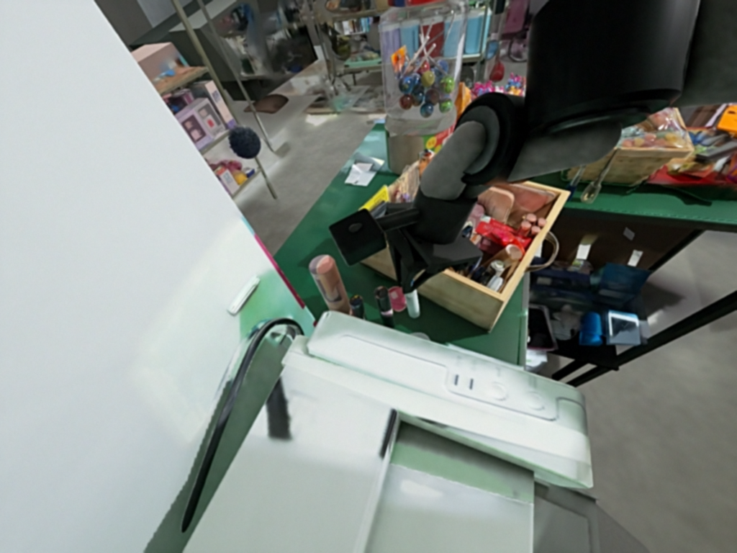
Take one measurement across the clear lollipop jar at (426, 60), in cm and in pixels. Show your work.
Real size: about 15.8 cm
Edges: (381, 60), (461, 60)
Apparent size = 461 - 381 = 80 px
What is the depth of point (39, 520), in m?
0.141
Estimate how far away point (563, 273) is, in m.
0.898
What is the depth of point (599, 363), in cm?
91.3
